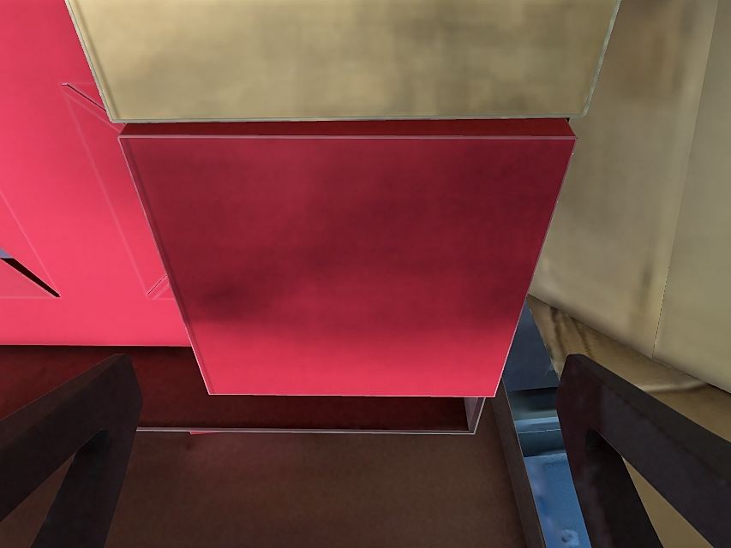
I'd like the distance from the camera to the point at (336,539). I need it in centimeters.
33.9 centimetres.
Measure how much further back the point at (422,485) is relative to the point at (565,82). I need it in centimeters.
27.9 centimetres.
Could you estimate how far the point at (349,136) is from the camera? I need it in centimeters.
8.9 centimetres.
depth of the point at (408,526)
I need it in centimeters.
34.7 centimetres.
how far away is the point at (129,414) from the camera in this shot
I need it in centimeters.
10.5 centimetres.
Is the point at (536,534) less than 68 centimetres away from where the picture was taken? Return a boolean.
True
